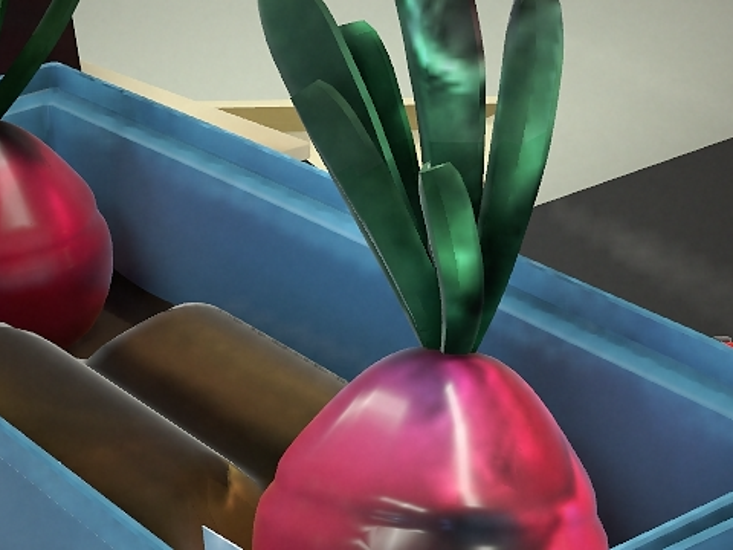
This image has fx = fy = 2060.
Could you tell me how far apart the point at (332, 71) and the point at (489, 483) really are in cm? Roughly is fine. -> 7 cm
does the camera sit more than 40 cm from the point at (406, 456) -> no
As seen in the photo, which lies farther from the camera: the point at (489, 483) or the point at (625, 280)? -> the point at (625, 280)
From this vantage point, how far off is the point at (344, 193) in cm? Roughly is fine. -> 31 cm
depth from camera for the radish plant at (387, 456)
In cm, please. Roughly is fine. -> 30 cm
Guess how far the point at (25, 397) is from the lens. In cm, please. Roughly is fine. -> 36 cm
